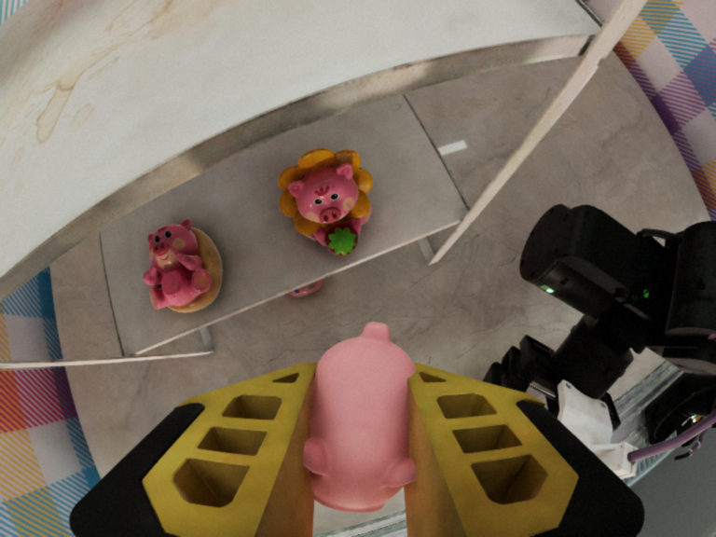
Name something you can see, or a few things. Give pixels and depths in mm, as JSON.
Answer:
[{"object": "pink plastic toy", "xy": [361, 405], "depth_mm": 71}]

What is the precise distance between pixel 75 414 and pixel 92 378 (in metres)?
0.129

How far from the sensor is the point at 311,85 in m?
0.064

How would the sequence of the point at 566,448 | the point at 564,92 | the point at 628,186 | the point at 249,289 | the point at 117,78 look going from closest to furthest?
the point at 566,448 < the point at 117,78 < the point at 564,92 < the point at 249,289 < the point at 628,186

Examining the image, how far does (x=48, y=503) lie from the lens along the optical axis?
0.264 metres

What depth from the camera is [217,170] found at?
25.0cm

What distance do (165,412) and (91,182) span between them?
1.356 feet

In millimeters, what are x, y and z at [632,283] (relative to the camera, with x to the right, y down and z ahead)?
(160, 9, 158)

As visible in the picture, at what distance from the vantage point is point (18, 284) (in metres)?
0.068

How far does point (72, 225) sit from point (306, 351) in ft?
1.099

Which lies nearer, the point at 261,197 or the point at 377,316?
the point at 261,197

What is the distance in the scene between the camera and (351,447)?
6.7 centimetres

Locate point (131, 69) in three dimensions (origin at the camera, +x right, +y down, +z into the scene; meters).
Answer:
(-0.061, -0.054, 0.069)

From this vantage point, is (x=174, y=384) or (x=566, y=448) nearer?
(x=566, y=448)

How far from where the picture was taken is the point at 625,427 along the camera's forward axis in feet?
1.133

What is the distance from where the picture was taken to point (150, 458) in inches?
1.64

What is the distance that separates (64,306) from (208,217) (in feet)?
1.272

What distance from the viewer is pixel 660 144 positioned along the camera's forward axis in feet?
1.373
